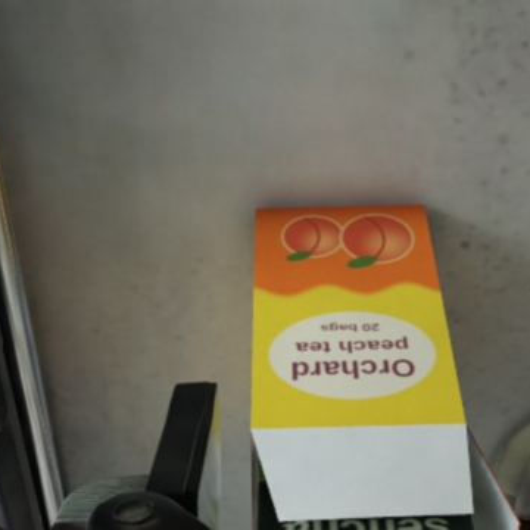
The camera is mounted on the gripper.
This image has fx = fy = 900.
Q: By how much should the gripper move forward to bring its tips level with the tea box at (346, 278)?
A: 15.3 cm
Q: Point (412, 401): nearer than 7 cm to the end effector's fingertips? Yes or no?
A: no
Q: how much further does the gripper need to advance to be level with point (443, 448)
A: 8.6 cm
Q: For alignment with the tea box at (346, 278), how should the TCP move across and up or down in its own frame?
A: 0.8 cm to the left, 2.8 cm down
